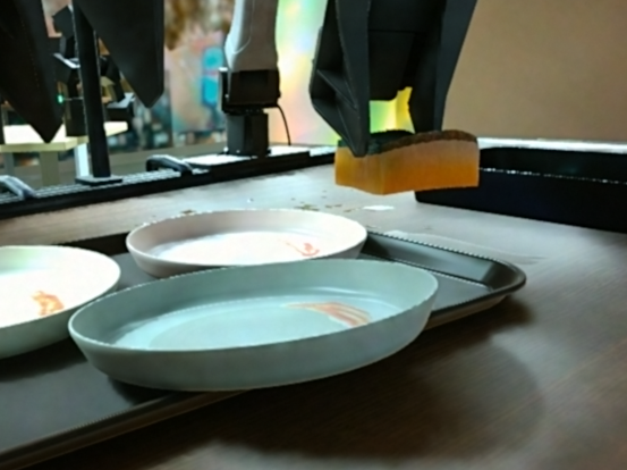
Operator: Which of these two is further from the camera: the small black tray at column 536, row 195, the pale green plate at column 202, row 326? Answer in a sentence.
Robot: Of the small black tray at column 536, row 195 and the pale green plate at column 202, row 326, the one sitting further away is the small black tray.
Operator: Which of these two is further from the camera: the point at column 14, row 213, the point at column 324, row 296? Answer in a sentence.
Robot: Of the point at column 14, row 213 and the point at column 324, row 296, the one sitting further away is the point at column 14, row 213.
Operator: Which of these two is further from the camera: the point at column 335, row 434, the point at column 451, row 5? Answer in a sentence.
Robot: Of the point at column 335, row 434 and the point at column 451, row 5, the one sitting further away is the point at column 451, row 5.
